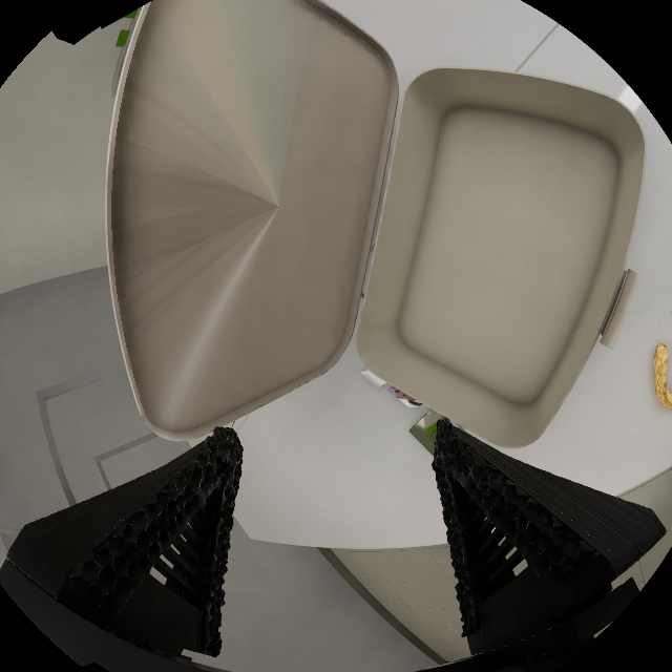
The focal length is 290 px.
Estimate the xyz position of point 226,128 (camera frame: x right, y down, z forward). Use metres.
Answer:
(-0.054, -0.102, 0.109)

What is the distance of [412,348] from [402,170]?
18.9 centimetres

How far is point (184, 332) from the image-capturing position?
5.69 inches

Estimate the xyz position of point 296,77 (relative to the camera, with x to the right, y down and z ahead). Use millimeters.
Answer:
(-23, -150, 118)

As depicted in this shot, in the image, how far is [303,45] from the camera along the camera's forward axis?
107 millimetres

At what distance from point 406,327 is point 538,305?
0.145 m

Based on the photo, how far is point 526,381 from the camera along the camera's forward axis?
23.6 cm

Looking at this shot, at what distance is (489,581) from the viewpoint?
49mm

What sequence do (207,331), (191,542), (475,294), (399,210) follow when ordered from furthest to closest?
(475,294) → (399,210) → (207,331) → (191,542)

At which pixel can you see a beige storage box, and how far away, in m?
(217, 336), 0.165 m

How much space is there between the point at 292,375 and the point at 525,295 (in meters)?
0.221

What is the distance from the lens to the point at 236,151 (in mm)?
120

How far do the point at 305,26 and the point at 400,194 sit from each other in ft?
0.513

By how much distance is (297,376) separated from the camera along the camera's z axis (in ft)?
0.814

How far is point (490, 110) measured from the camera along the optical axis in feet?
0.599

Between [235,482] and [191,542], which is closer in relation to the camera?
[191,542]

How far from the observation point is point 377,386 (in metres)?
0.361
